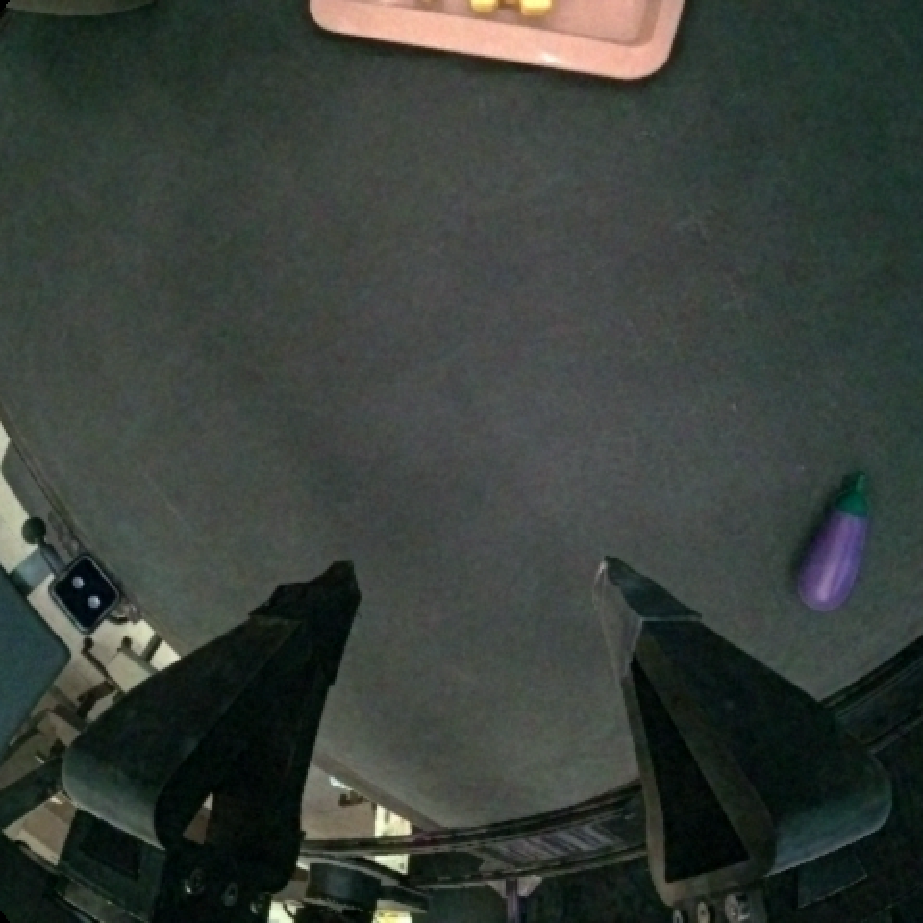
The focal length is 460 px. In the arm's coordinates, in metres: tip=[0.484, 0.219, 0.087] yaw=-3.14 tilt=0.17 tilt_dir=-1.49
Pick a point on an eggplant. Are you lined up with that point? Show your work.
Eggplant: at (839, 558)
Going straight down, the gripper lands at: (490, 429)
Offset right in the picture ≈ 0.185 m
Offset up in the picture ≈ -0.058 m
Picture right, in the arm's axes = (cos(yaw), sin(yaw)) = (cos(-3.14), sin(-3.14)) = (-1.000, -0.002)
Picture up, in the arm's axes = (-sin(yaw), cos(yaw)) = (0.002, -1.000)
Move = offset right × picture right + offset up × picture up = 0.185 × (-1.000, -0.002) + (-0.058) × (0.002, -1.000) = (-0.185, 0.058) m
New position = tip + move = (0.484, 0.219) + (-0.185, 0.058) = (0.299, 0.277) m
Distance to move = √((-0.185)² + 0.058²) = 0.194 m
Lined up (within 0.02 m)? 0.194 ≥ 0.02, so no
